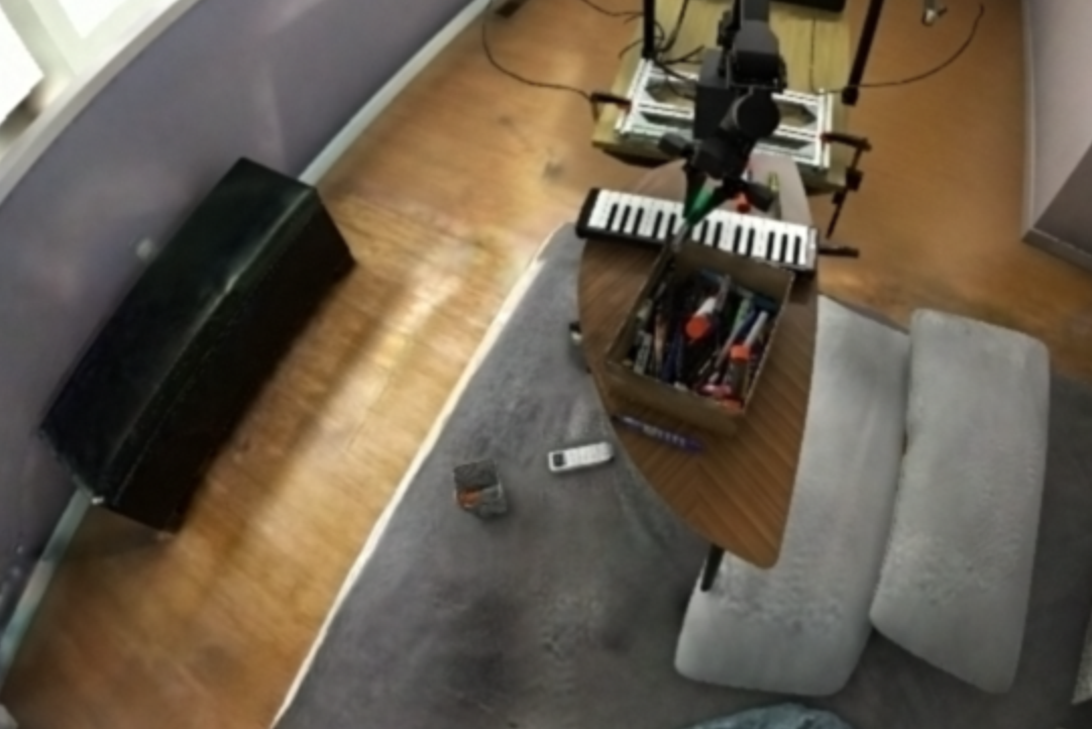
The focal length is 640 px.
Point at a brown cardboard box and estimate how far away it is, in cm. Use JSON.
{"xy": [671, 402], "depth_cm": 87.7}
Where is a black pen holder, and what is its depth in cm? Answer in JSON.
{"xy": [483, 511], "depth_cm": 132.0}
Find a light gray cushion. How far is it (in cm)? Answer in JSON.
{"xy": [947, 495], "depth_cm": 104.2}
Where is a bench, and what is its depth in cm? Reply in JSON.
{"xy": [110, 439], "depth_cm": 140.7}
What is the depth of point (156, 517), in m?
1.58
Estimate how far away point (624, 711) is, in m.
1.08
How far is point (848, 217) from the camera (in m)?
2.33
